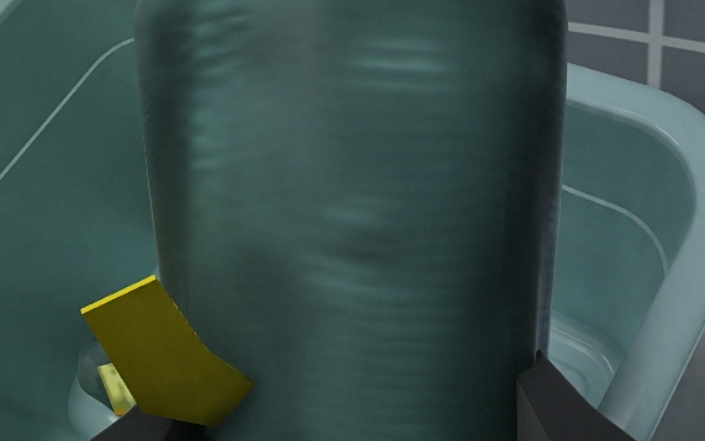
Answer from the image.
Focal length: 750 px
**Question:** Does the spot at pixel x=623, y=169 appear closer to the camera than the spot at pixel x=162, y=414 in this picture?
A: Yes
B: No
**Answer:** B

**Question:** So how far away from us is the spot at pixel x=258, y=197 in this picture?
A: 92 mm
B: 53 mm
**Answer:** A

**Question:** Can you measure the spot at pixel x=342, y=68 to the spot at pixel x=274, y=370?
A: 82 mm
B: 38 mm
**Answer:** B

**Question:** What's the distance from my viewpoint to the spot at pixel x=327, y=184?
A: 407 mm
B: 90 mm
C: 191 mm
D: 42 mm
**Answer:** B

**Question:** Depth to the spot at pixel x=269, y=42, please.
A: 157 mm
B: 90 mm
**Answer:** B

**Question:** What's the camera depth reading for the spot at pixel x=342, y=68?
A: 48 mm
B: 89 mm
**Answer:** B

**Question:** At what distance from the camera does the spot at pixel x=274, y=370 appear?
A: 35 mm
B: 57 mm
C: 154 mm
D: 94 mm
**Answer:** D

